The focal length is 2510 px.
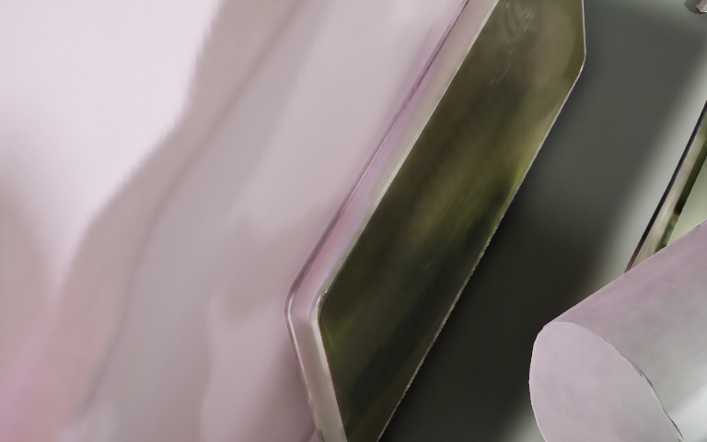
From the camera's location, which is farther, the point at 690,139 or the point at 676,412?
the point at 690,139

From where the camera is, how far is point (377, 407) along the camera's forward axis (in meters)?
1.01

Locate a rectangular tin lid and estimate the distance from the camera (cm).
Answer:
(374,290), 95.2 cm

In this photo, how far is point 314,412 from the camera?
97.1cm

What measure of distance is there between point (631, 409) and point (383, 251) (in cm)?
34.0

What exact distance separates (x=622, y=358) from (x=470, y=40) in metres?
0.35

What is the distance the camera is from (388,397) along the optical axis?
101.6cm

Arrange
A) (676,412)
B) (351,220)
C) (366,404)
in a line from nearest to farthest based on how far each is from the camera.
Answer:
(676,412) < (351,220) < (366,404)

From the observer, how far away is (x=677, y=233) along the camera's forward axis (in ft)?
3.50

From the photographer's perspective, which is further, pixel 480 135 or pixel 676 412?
pixel 480 135

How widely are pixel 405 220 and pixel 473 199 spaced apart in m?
0.08

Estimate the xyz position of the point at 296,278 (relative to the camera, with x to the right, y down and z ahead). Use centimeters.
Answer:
(-2.0, 2.1, 90.2)

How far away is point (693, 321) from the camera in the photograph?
621mm

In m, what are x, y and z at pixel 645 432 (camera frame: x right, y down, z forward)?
(0.071, 0.052, 0.612)

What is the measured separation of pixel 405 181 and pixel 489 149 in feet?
0.30

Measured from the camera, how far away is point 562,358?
0.62 metres

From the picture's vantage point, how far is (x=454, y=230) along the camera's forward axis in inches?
40.13

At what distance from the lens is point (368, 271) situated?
93.8cm
